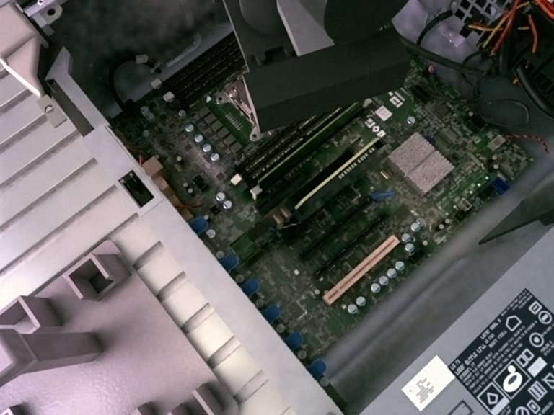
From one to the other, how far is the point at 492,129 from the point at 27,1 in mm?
414

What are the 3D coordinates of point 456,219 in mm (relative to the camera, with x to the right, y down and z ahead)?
(169, 11, 394)

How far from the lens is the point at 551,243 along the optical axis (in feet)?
0.780

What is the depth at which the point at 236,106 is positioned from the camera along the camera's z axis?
0.428 metres

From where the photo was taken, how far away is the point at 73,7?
0.317 metres

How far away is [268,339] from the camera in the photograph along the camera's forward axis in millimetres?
226

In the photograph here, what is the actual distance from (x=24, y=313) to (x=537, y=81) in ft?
1.727

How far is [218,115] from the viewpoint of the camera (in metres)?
0.431

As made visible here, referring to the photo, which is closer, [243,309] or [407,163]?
[243,309]

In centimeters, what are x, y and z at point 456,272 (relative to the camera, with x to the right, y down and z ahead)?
(14.7, 5.3, 34.1)

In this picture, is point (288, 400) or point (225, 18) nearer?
point (288, 400)

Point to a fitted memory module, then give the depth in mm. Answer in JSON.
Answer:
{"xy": [297, 153], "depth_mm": 388}

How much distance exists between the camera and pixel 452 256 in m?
0.394

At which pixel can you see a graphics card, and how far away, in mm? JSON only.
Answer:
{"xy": [328, 177], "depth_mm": 336}

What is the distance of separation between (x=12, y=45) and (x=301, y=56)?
7.78 inches

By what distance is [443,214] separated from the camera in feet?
1.299

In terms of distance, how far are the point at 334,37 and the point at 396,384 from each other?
17.8cm

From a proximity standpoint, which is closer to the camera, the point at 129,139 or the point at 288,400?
the point at 288,400

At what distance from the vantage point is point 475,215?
404 millimetres
